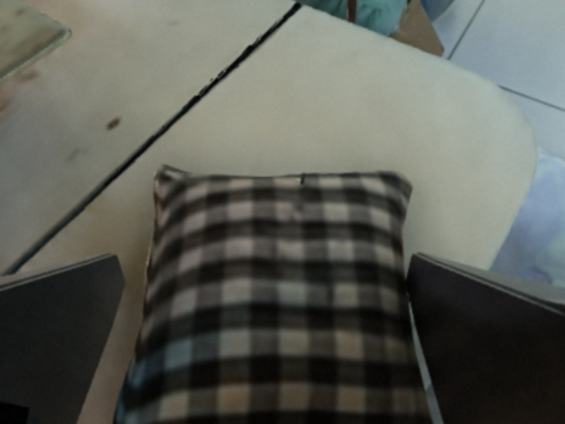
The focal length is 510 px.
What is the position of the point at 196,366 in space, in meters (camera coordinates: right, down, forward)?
(-0.019, 0.033, 0.114)

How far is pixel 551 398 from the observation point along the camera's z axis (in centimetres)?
6.8

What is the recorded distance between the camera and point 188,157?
192 mm

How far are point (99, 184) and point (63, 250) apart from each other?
28 mm

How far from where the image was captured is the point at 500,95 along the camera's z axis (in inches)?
7.95

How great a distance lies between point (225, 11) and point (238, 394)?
0.18 meters

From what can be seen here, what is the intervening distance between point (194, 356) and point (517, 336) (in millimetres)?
68

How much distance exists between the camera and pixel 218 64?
21.7cm

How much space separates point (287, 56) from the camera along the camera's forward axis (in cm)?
21.9

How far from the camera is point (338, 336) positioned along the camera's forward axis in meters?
0.12

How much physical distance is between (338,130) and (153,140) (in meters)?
0.07

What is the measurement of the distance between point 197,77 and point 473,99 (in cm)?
11.4

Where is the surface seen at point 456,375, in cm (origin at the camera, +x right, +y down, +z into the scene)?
(3.4, 3.1, 10.1)

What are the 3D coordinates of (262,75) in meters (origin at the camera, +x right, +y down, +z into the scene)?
(-0.009, -0.059, 0.213)

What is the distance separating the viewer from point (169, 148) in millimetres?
194

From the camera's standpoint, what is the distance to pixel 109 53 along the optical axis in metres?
0.22

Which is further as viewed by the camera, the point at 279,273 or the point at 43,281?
the point at 279,273

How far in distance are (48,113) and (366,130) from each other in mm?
128

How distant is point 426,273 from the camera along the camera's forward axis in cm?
11.7
